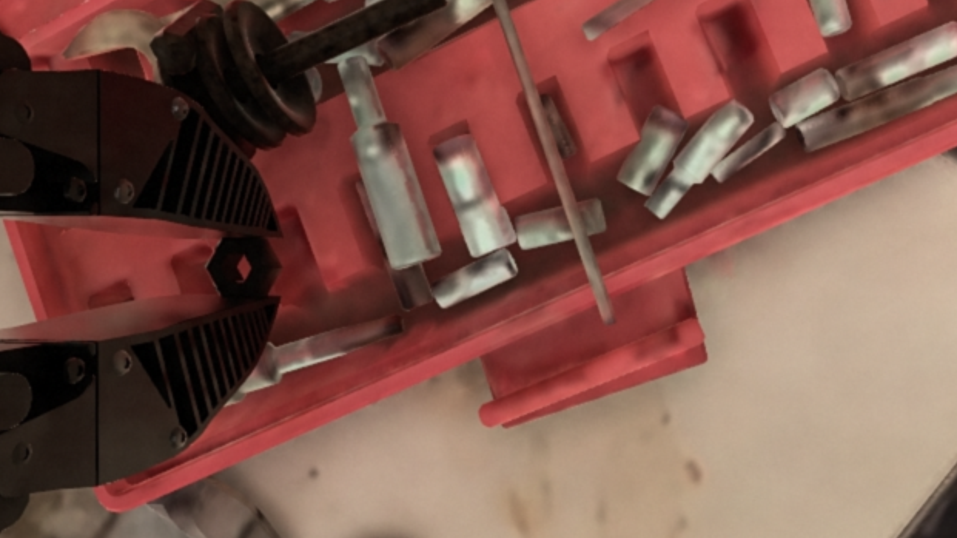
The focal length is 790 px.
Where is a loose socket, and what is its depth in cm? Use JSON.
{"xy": [487, 267], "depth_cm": 19.1}
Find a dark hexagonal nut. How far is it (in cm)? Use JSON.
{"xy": [239, 247], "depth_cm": 17.3}
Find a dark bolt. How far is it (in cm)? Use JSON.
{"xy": [244, 57], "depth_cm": 16.3}
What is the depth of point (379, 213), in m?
0.179
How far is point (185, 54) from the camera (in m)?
0.161
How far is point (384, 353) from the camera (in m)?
0.193
